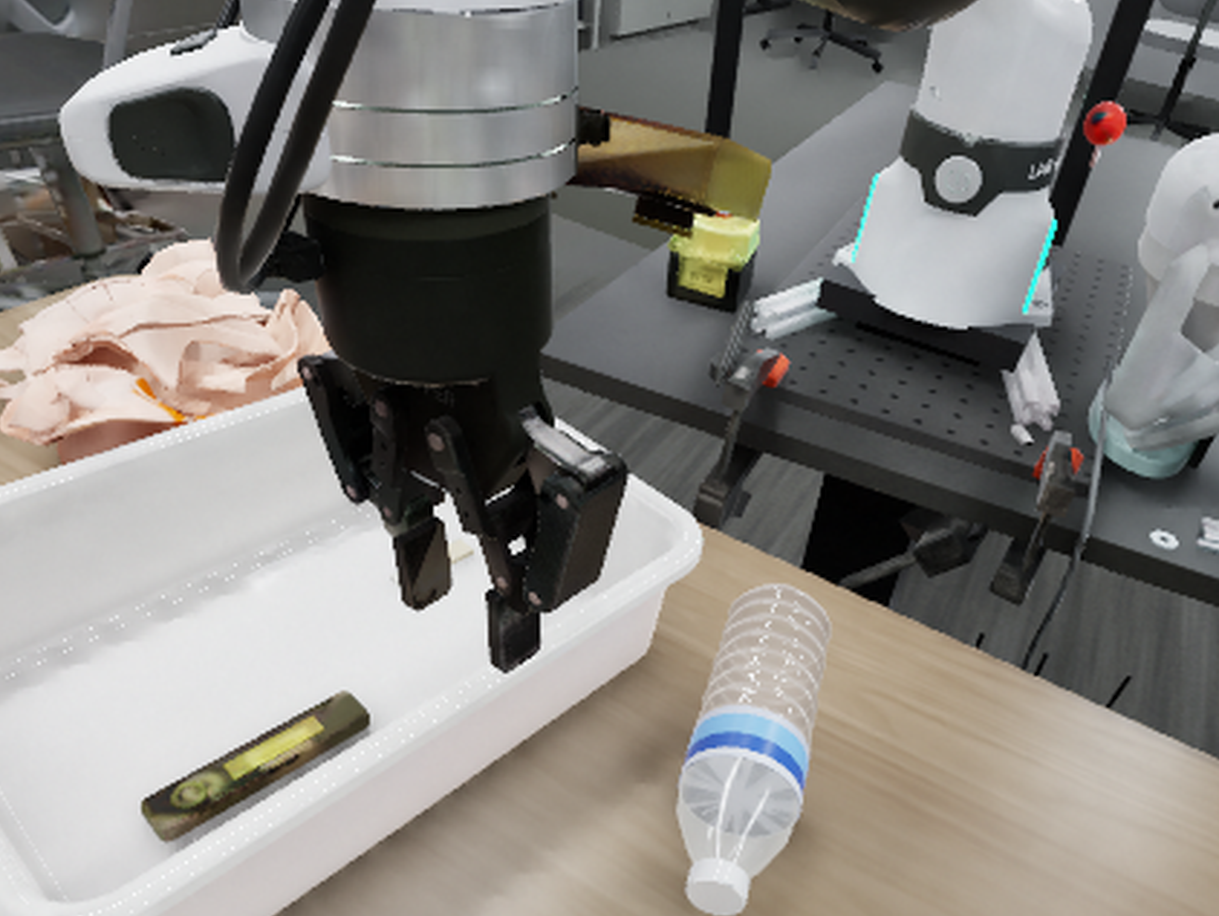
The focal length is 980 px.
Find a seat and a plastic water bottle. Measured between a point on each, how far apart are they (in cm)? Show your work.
Seat: pixel (24, 108), depth ≈ 155.9 cm
Plastic water bottle: pixel (720, 804), depth ≈ 45.5 cm
Offset in the image plane ≈ 132.9 cm
Depth offset = 155.9 − 45.5 = 110.4 cm
Straight-line distance = √(offset in the image plane² + depth offset²) = √(132.9² + 110.4²) = 172.8 cm
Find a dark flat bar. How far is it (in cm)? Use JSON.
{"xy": [212, 781], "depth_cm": 47.2}
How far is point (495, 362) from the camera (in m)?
0.29
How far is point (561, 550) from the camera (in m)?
0.31
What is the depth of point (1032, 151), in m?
0.71
